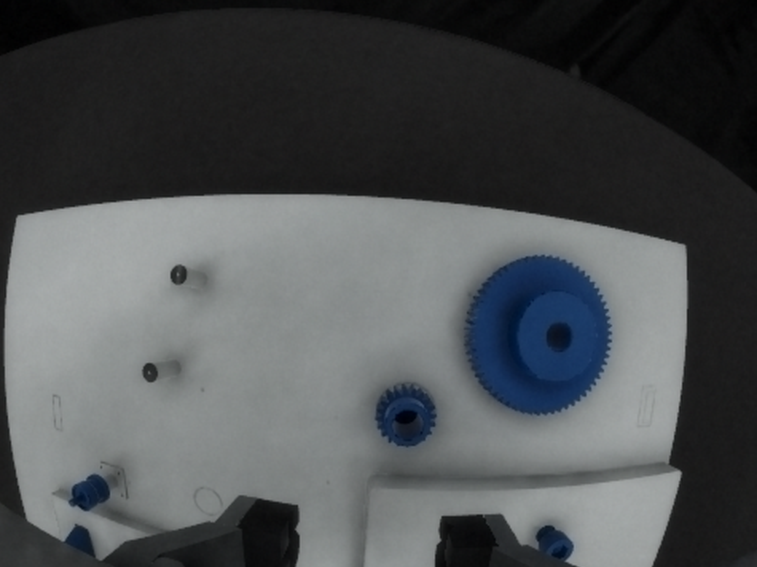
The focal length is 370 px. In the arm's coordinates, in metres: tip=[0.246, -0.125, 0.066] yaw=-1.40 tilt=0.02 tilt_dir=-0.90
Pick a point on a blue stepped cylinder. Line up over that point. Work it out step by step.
Blue stepped cylinder: at (94, 484)
Where the gripper would land: (373, 453)
Offset right in the picture: about -0.127 m
Offset up in the picture: about -0.031 m
Picture right, in the arm's axes = (cos(yaw), sin(yaw)) = (cos(-1.40), sin(-1.40)) = (0.170, -0.985)
Picture up, in the arm's axes = (-sin(yaw), cos(yaw)) = (0.985, 0.170)
Move = offset right * picture right + offset up * picture up = -0.127 * (0.170, -0.985) + (-0.031) * (0.985, 0.170) = (-0.052, 0.120) m
Target = tip + move = (0.246, -0.125) + (-0.052, 0.120) = (0.194, -0.005) m
Length of the move = sqrt((-0.052)^2 + 0.120^2) = 0.131 m
Already lined up (within 0.02 m)? 0.131 >= 0.02, so no
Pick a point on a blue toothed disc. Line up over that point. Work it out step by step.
Blue toothed disc: at (515, 383)
Where the gripper would land: (373, 453)
Offset right in the picture: about 0.051 m
Offset up in the picture: about 0.034 m
Picture right, in the arm's axes = (cos(yaw), sin(yaw)) = (cos(-1.40), sin(-1.40)) = (0.170, -0.985)
Picture up, in the arm's axes = (-sin(yaw), cos(yaw)) = (0.985, 0.170)
Move = offset right * picture right + offset up * picture up = 0.051 * (0.170, -0.985) + 0.034 * (0.985, 0.170) = (0.042, -0.044) m
Target = tip + move = (0.246, -0.125) + (0.042, -0.044) = (0.288, -0.169) m
Length of the move = sqrt(0.042^2 + (-0.044)^2) = 0.061 m
Already lined up (within 0.02 m)? 0.061 >= 0.02, so no
